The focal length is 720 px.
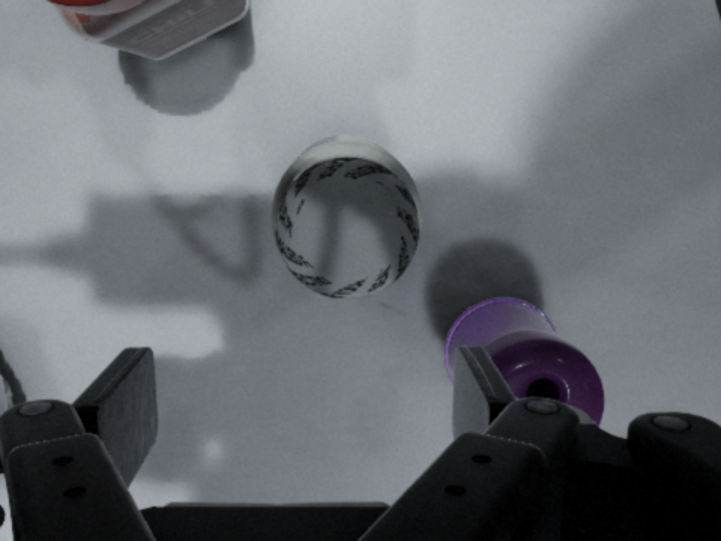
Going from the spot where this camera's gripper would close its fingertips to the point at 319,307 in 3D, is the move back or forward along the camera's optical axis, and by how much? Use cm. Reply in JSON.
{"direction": "forward", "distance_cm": 12.0}

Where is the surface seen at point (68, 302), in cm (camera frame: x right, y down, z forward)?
(-11.7, 1.3, 28.4)

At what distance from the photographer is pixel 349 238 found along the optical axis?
0.20 meters

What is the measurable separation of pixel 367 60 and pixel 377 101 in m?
0.01

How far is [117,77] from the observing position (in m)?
0.27

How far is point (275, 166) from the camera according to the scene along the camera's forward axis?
275 millimetres

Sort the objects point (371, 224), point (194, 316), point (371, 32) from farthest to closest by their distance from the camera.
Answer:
point (194, 316)
point (371, 32)
point (371, 224)

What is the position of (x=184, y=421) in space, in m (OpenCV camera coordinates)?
(-0.073, 0.063, 0.297)

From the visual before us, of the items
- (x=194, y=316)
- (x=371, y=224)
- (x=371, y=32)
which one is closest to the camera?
(x=371, y=224)

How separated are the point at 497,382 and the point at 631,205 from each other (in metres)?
0.17

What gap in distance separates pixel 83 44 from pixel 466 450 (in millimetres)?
233

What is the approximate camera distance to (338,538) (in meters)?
0.08

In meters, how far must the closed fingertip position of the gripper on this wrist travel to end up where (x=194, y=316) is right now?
0.13

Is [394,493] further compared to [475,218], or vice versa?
[394,493]

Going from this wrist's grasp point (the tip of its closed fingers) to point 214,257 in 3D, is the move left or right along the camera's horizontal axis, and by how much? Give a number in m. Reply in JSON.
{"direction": "left", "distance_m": 0.045}

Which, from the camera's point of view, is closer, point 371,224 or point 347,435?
point 371,224

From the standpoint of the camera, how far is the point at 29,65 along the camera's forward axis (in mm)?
265

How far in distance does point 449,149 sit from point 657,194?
8.3 cm

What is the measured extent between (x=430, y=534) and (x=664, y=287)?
9.71 inches

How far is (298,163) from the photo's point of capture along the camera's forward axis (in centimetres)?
21.3

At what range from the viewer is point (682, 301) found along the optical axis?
29.2 cm

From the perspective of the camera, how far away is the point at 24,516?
0.08 meters

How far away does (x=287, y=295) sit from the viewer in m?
0.29

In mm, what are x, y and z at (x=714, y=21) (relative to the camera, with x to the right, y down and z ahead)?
(131, -92, 269)

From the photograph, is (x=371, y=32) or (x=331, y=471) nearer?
(x=371, y=32)

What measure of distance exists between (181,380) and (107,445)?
0.17m

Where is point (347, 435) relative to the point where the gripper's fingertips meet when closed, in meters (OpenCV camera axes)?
(0.007, 0.044, 0.132)
